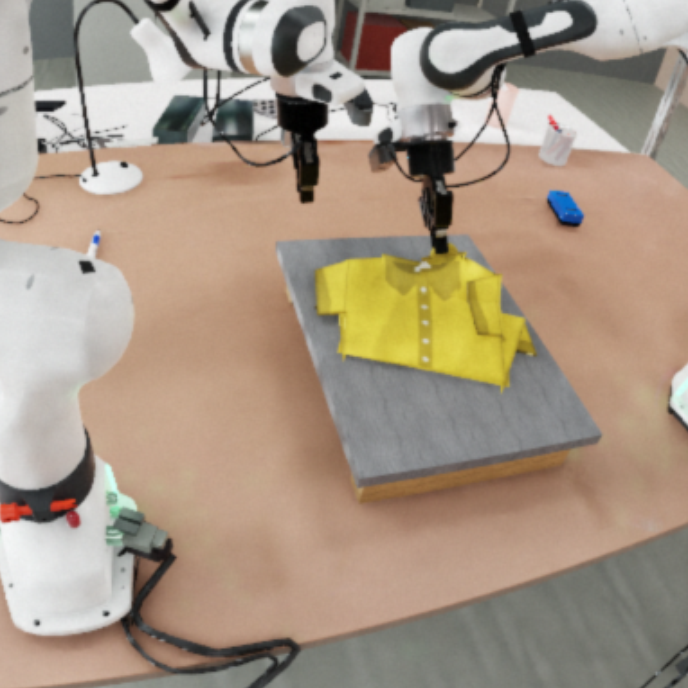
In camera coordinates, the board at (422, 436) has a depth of 82.0 cm.
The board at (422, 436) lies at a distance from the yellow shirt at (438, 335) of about 18.6 cm.
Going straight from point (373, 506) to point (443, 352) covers 24.2 cm.
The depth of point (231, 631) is 68.6 cm.
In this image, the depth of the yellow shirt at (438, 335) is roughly 94.9 cm.
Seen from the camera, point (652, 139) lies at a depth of 192.0 cm.
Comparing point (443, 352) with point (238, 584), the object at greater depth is point (443, 352).
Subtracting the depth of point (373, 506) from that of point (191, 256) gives 33.5 cm.
